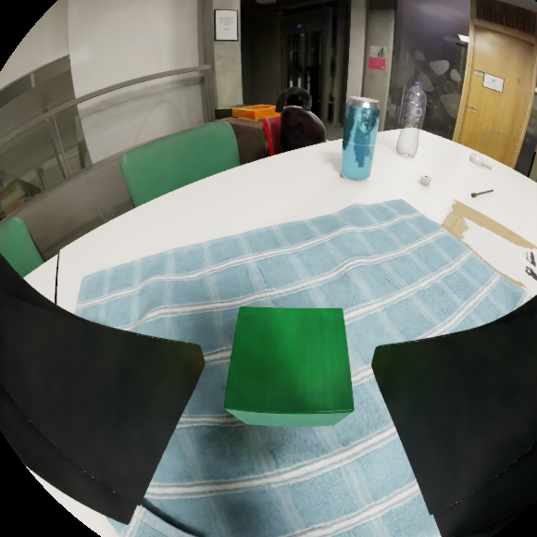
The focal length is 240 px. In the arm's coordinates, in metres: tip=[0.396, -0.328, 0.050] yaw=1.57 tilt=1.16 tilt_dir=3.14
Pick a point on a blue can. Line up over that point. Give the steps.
Blue can: pixel (368, 124)
Where the gripper would land: (288, 389)
Gap right in the picture ≈ 0.132 m
Gap up in the picture ≈ 0.392 m
Picture right, in the arm's axes = (cos(yaw), sin(yaw)) = (cos(1.57), sin(1.57)) = (0.001, 1.000)
Picture up, in the arm's axes = (-sin(yaw), cos(yaw)) = (-1.000, 0.001)
Move = gap right × picture right + gap up × picture up = 0.132 × (0.001, 1.000) + 0.392 × (-1.000, 0.001) = (-0.392, 0.132) m
Goal = tip + move = (0.396, -0.328) + (-0.392, 0.132) = (0.004, -0.196) m
Distance to move = √((-0.392)² + 0.132²) = 0.414 m
Lined up already (within 0.02 m)? 0.414 ≥ 0.02, so no
